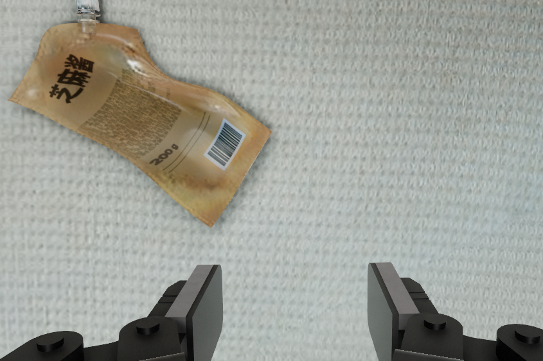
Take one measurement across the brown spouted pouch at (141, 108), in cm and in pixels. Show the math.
Actual size ≈ 18.6 cm
Edge pixels: (39, 44), (246, 174)
Apparent size = √((246 - 39)² + (174 - 44)²) = 244 px
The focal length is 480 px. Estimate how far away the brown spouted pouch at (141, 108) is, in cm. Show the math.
Distance = focal length · actual size / apparent size = 480 · 18.6 / 244 = 36.6 cm
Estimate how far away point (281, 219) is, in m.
0.389
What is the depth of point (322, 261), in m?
0.393
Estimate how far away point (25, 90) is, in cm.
36.3
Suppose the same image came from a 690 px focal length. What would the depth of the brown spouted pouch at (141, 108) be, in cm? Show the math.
Distance = focal length · actual size / apparent size = 690 · 18.6 / 244 = 52.6 cm
